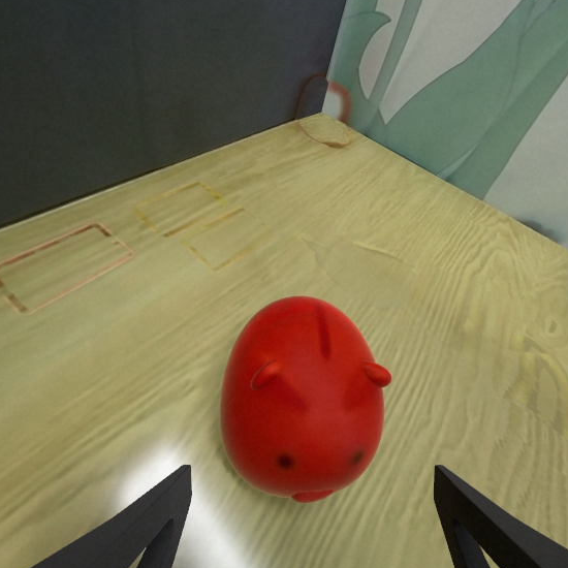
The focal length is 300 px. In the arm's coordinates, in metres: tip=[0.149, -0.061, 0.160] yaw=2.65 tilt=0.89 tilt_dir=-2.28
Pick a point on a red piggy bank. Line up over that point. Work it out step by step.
Red piggy bank: at (291, 386)
Going straight down, the gripper lands at: (263, 502)
Offset right in the picture ≈ -0.004 m
Offset up in the picture ≈ 0.040 m
Picture right, in the arm's axes = (cos(yaw), sin(yaw)) = (cos(2.65), sin(2.65)) = (-0.882, 0.472)
Picture up, in the arm's axes = (-sin(yaw), cos(yaw)) = (-0.472, -0.882)
Move = offset right × picture right + offset up × picture up = -0.004 × (-0.882, 0.472) + 0.040 × (-0.472, -0.882) = (-0.015, -0.037) m
New position = tip + move = (0.149, -0.061) + (-0.015, -0.037) = (0.134, -0.098) m
Distance to move = √((-0.015)² + (-0.037)²) = 0.040 m
Already lined up (within 0.02 m)? 0.040 ≥ 0.02, so no
